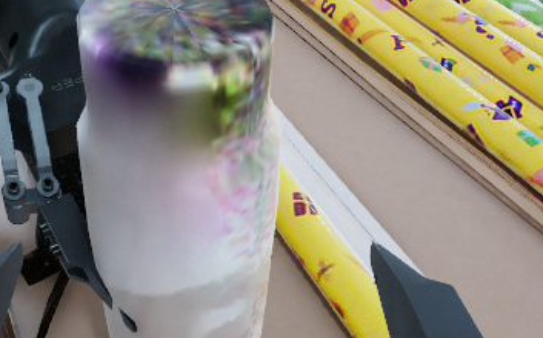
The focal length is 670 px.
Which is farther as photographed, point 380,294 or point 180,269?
point 180,269

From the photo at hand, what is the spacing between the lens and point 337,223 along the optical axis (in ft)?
1.48

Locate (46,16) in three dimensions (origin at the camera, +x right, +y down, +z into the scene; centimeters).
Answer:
(-10.0, -6.8, 28.7)

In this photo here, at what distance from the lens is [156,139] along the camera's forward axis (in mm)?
184

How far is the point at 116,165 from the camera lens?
197 millimetres

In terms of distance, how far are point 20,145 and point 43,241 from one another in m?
0.14

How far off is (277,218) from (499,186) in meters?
0.16

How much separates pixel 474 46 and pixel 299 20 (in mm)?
157

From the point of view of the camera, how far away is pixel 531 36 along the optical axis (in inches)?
21.02

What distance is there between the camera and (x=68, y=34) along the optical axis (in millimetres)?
294

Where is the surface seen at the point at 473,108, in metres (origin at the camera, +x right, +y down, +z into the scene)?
(0.146, -0.045, 0.504)

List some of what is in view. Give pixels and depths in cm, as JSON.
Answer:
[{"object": "white flask", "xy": [216, 197], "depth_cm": 19.8}, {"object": "brown strip", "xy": [511, 194], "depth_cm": 47.5}, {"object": "yellow tube", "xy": [469, 36], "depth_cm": 54.0}]

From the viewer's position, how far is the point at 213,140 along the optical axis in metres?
0.19

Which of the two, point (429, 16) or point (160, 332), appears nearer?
point (160, 332)

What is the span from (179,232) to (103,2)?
2.87 inches

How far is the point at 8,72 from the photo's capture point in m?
0.28

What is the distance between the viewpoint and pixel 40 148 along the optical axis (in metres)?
0.26

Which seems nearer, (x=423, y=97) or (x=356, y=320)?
(x=356, y=320)
